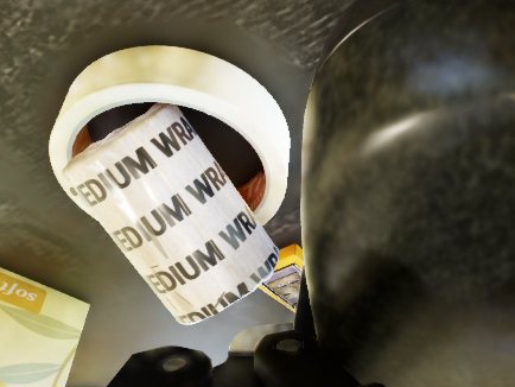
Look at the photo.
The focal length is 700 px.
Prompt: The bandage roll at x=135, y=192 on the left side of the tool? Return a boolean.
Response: true

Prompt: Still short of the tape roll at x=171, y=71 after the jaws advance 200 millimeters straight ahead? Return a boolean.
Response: false

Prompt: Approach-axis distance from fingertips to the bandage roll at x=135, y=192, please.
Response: That'd be 8.8 centimeters.

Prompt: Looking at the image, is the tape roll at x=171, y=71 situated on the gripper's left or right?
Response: Left, no doubt.

